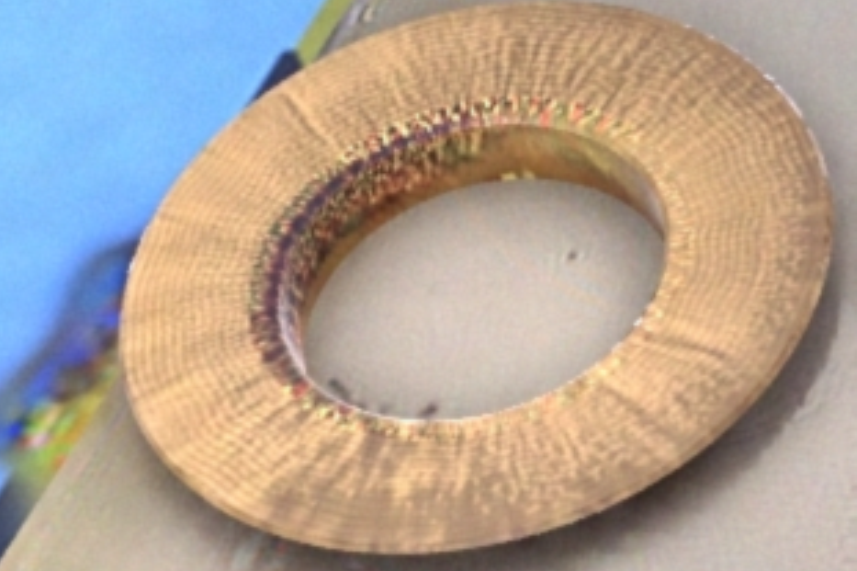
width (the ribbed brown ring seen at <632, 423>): 0.135 metres.
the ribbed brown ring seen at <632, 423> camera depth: 0.882 metres.
